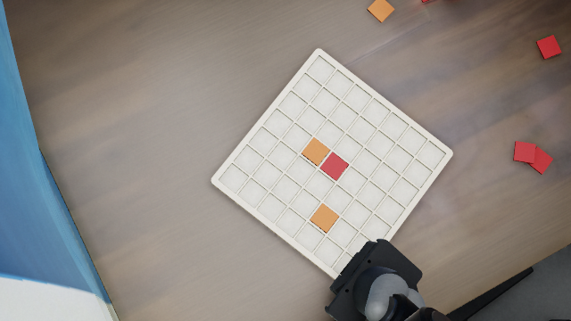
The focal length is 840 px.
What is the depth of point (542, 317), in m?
1.59
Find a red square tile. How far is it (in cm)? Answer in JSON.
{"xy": [335, 163], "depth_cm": 102.9}
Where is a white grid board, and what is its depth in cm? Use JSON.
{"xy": [316, 99], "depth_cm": 104.4}
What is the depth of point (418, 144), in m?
1.05
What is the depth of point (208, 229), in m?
1.00
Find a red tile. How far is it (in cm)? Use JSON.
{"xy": [525, 152], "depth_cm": 106.1}
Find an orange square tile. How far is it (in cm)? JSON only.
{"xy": [326, 215], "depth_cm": 101.7}
